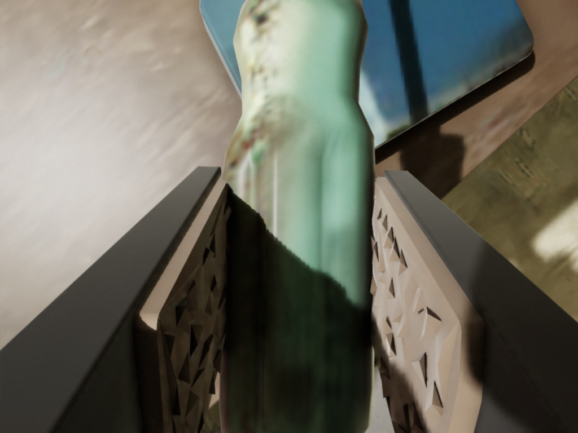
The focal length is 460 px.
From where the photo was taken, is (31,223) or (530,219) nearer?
(31,223)

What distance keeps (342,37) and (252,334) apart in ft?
0.159

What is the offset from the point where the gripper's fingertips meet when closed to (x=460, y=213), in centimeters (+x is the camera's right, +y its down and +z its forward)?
(36.0, -1.1, 89.1)

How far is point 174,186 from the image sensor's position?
0.169m

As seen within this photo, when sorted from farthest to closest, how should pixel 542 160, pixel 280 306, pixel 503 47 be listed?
pixel 542 160
pixel 503 47
pixel 280 306

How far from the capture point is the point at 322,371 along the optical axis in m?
0.070

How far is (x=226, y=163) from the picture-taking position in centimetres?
7.3

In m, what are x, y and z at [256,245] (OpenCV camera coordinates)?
(-0.005, 0.004, 0.071)

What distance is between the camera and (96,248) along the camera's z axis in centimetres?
17.0

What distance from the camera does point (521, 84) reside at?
0.168 m

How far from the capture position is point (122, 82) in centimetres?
16.9

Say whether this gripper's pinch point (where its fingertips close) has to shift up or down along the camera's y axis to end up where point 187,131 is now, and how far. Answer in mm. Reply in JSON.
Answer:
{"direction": "up", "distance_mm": 36}

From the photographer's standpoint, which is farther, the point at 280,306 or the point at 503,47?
the point at 503,47

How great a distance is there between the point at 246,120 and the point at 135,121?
111 mm

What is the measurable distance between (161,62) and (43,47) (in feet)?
0.143

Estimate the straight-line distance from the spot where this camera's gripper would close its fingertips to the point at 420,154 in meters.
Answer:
0.102

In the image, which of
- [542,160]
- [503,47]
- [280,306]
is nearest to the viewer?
[280,306]

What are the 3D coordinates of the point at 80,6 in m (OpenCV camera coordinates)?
(-0.076, -0.077, 0.169)

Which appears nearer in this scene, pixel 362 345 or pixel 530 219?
pixel 362 345

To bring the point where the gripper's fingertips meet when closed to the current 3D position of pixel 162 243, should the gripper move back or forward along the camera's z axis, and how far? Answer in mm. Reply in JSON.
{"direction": "back", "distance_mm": 34}

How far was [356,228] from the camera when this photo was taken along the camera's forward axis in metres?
0.071

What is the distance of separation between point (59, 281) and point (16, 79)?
0.249 feet

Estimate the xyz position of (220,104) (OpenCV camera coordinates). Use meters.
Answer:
(-0.025, -0.041, 0.169)

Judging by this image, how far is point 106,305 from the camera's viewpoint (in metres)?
0.036

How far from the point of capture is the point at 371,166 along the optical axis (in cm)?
7.4
